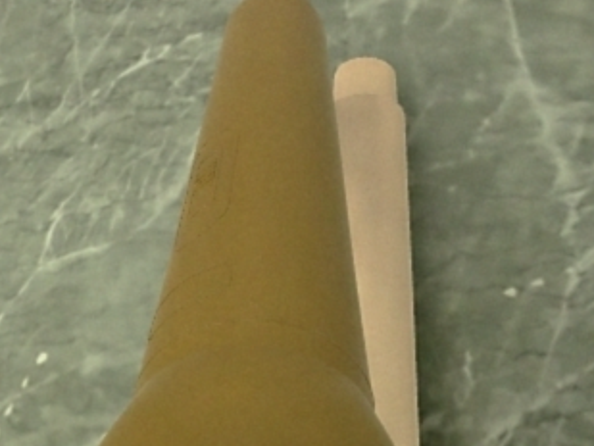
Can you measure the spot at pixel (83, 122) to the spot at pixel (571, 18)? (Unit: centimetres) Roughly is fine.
22
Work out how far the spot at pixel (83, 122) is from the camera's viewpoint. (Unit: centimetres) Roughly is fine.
35
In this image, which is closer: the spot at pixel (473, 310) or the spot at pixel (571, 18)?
spot at pixel (473, 310)
